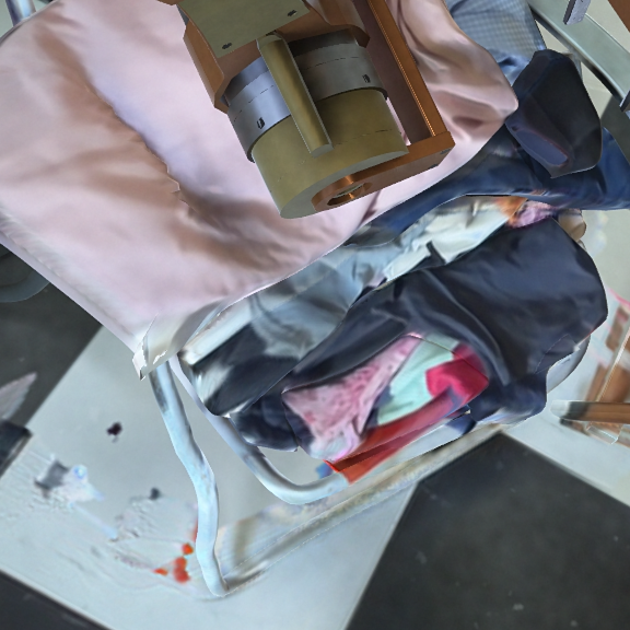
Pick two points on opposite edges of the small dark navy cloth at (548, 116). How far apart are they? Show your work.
Actual size ≈ 7.8 cm
Opposite edges: (512, 133), (590, 97)
Size in pixels = √((590 - 512)² + (133 - 97)²) = 86 px
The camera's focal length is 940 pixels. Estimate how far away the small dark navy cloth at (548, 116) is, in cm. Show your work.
Distance = focal length · actual size / size in pixels = 940 · 7.8 / 86 = 85.3 cm
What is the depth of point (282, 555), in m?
1.08
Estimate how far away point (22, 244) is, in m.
0.67
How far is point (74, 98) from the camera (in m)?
0.69
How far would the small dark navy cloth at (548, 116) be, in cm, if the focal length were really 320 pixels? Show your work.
Distance = focal length · actual size / size in pixels = 320 · 7.8 / 86 = 29.0 cm
